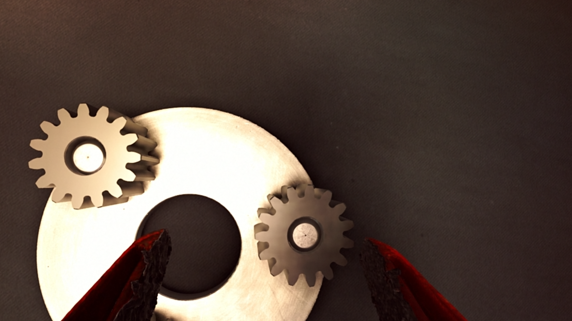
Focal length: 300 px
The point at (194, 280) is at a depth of 15.0 centimetres.
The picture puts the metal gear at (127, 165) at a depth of 11.9 centimetres.
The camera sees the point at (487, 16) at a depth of 17.9 centimetres.
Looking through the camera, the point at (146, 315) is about 7.1 centimetres away.
